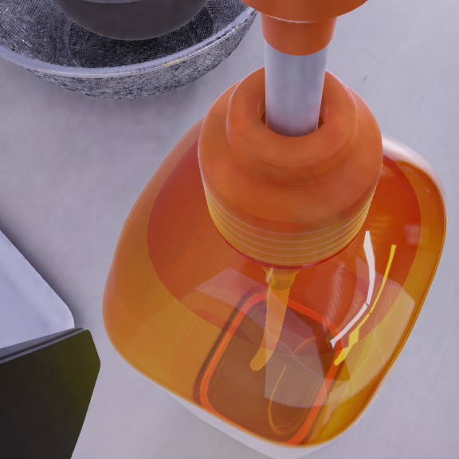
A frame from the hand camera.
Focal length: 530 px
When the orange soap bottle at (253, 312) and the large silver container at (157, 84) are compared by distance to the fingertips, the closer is the orange soap bottle.
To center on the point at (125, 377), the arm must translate left.
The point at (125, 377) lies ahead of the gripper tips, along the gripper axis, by twelve centimetres.
